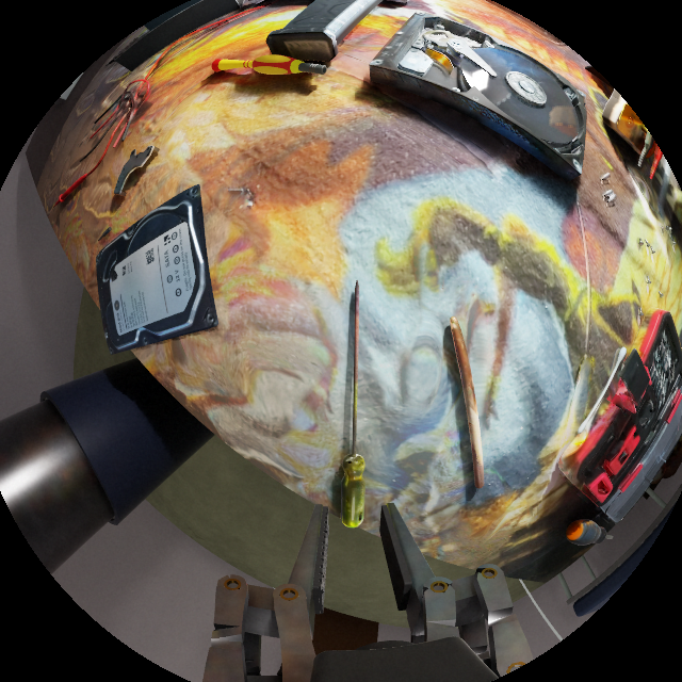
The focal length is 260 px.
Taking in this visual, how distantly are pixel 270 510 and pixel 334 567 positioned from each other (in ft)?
1.997

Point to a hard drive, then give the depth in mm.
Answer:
(172, 274), 146 mm

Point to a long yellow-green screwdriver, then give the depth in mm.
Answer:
[354,468], 140 mm

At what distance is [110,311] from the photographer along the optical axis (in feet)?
0.534

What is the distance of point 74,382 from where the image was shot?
6.99 inches

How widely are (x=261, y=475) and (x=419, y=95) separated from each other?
130.7 centimetres

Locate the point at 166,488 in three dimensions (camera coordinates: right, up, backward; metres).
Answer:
(-1.161, -0.984, -1.234)

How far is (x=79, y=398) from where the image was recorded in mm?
162

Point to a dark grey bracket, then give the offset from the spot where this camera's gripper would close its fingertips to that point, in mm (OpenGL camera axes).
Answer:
(140, 157), offset (-175, 255, -6)

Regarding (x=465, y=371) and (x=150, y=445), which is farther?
(x=150, y=445)

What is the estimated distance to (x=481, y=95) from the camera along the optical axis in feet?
0.276

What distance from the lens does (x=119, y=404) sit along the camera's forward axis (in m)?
0.201

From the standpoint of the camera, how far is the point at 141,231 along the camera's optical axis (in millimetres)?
145

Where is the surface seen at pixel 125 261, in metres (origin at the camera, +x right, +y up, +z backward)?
(-0.177, 0.065, -0.151)

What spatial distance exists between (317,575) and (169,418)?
0.916 ft

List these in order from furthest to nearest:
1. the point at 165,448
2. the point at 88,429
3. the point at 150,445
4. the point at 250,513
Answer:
the point at 250,513 > the point at 165,448 > the point at 150,445 > the point at 88,429

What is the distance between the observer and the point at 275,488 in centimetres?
106.0

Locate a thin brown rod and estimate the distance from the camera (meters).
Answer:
(472, 421), 0.132 meters

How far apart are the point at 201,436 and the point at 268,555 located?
156.6 cm

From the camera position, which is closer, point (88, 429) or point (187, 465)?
point (88, 429)

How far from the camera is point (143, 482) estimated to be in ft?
0.642
